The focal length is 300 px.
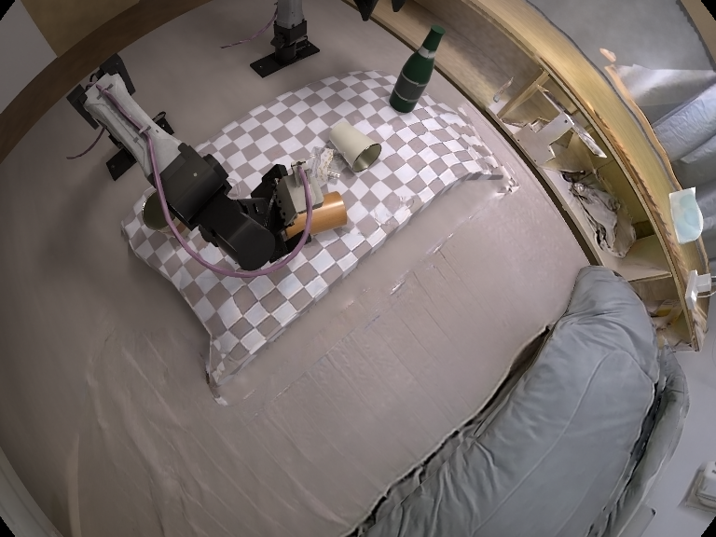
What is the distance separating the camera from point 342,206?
0.555m

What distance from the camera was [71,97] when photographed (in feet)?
0.698

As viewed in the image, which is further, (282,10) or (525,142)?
(525,142)

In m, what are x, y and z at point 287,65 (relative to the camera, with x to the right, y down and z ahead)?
(-0.208, -0.599, 0.729)

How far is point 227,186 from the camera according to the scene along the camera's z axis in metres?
0.357

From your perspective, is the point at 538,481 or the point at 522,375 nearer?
the point at 538,481

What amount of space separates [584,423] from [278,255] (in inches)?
31.04

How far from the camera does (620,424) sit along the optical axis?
474 millimetres

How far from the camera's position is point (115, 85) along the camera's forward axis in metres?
0.243

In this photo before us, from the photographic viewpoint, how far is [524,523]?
0.433m

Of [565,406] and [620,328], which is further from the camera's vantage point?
[620,328]

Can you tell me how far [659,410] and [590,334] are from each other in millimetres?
349

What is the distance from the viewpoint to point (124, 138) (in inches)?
10.38

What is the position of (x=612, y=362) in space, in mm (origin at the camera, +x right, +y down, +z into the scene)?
(661, 243, 553)

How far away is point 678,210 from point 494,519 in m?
0.987

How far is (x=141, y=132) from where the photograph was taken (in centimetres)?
26.6

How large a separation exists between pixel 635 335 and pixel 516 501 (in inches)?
21.92
